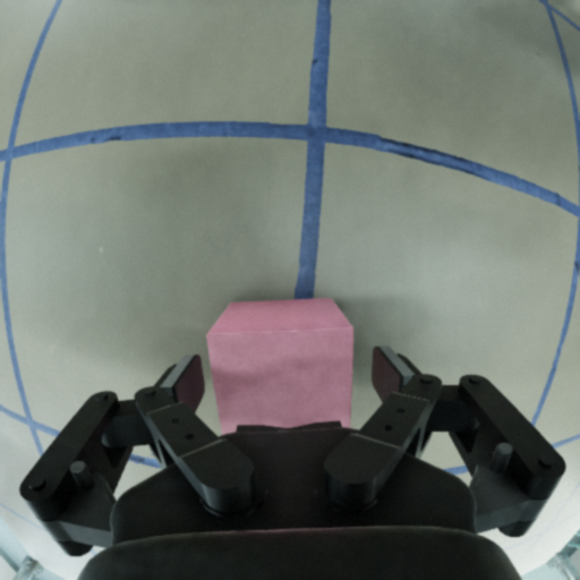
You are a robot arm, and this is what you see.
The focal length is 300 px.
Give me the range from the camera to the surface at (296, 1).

I'd estimate 5.3 in.

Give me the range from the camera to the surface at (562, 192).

I'd estimate 6.4 in.

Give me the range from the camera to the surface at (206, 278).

I'd estimate 6.7 in.

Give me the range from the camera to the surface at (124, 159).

I'd estimate 6.1 in.

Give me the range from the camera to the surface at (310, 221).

I'd estimate 6.5 in.

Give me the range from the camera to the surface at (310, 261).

I'd estimate 6.6 in.

